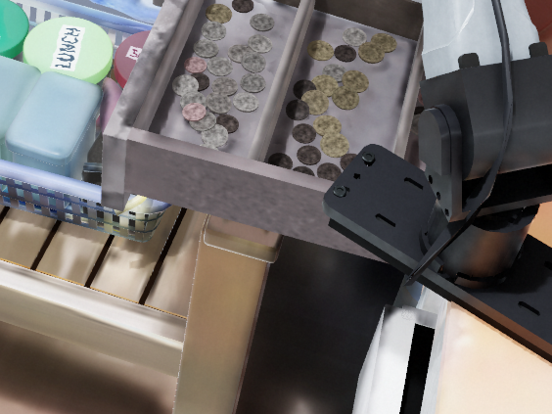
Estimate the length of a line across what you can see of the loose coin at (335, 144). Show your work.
Real span ~ 2.5 cm
Edges: (320, 144), (349, 144)
Apparent span = 349 - 320 = 29 px
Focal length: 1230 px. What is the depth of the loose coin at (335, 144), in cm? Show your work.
Depth = focal length * real span / apparent span = 1230 * 2.5 / 29 = 106.0 cm
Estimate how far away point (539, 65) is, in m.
0.747
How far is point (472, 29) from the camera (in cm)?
74.2
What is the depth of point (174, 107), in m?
1.071
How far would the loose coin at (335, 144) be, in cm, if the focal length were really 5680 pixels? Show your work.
Depth = focal length * real span / apparent span = 5680 * 2.5 / 29 = 489.7 cm
